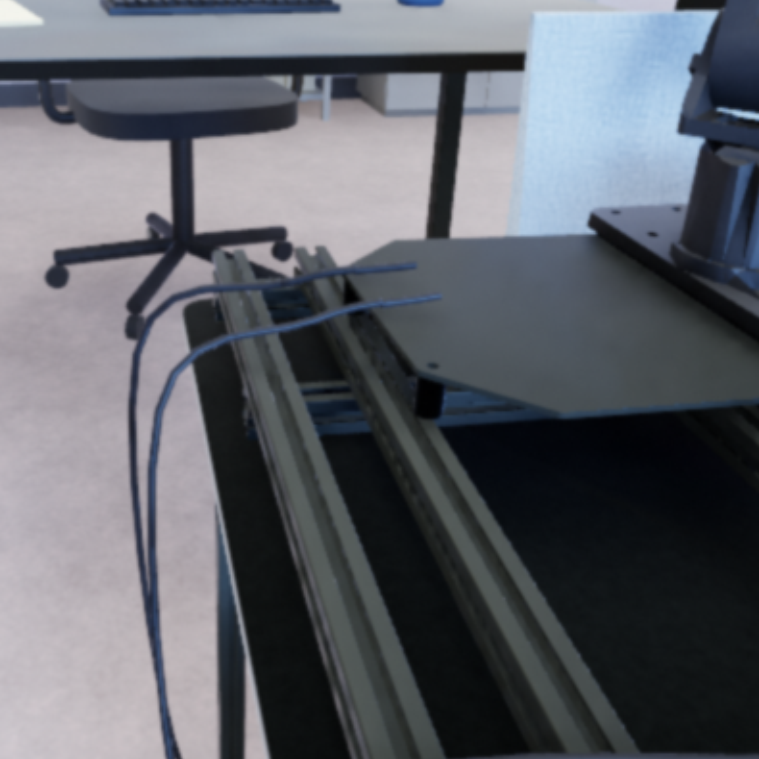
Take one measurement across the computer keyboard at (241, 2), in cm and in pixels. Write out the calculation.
Actual span ≈ 36.3 cm
Edge pixels: (100, 4), (336, 2)
Span in the image = √((336 - 100)² + (4 - 2)²) = 236 px
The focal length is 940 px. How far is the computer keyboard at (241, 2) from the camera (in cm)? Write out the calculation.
Depth = focal length × actual span / span in the image = 940 × 36.3 / 236 = 144.6 cm
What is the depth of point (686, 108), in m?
0.466
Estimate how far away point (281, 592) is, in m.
0.364
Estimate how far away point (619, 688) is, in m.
0.323
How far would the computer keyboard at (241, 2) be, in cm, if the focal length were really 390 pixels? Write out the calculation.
Depth = focal length × actual span / span in the image = 390 × 36.3 / 236 = 60.0 cm
